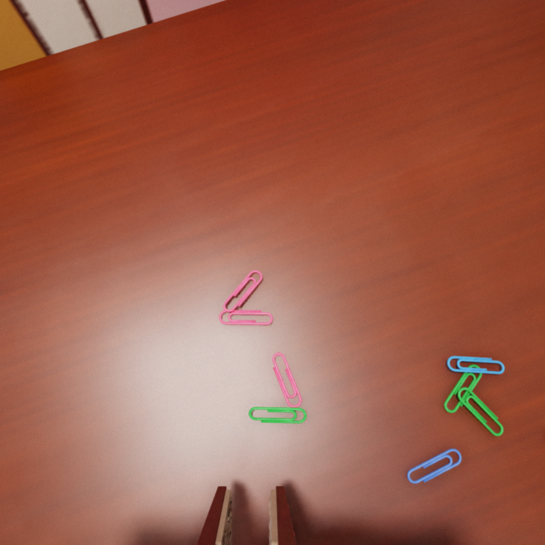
<question>Determine the distance from the blue paper clip at (424, 464) to the pink paper clip at (241, 284).</question>
<answer>~0.123 meters.</answer>
<question>From the green paper clip at (284, 408), how far is point (398, 366)?</question>
<answer>~0.062 meters.</answer>
<question>What's the as-the-crow-flies distance from point (421, 29) to point (480, 96)?</question>
<answer>~0.059 meters.</answer>
<question>How far from point (256, 192) is point (481, 448)?</question>
<answer>~0.174 meters.</answer>
<question>How far is the green paper clip at (284, 408) from where the picture was taken?</question>
<answer>~0.220 meters.</answer>
<question>Say which is nearer to the lens: point (256, 192) or the blue paper clip at (424, 464).</question>
<answer>The blue paper clip at (424, 464).</answer>
